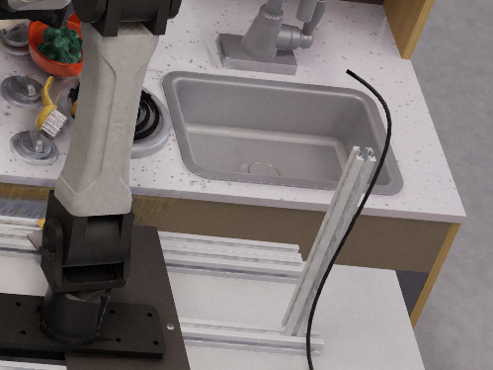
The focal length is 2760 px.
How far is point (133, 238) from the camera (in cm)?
293.7
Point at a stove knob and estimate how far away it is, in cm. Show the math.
Pixel: (40, 141)
Endpoints: (21, 134), (48, 155)
Apparent size = √((48 - 21)² + (155 - 134)²) = 34 px
Actual size ≈ 3.8 cm
Depth = focal length · actual size / apparent size = 2760 · 3.8 / 34 = 308.5 cm
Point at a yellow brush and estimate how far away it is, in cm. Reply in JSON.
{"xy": [55, 120], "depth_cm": 306.4}
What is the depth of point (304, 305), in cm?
286.7
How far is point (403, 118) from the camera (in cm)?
327.2
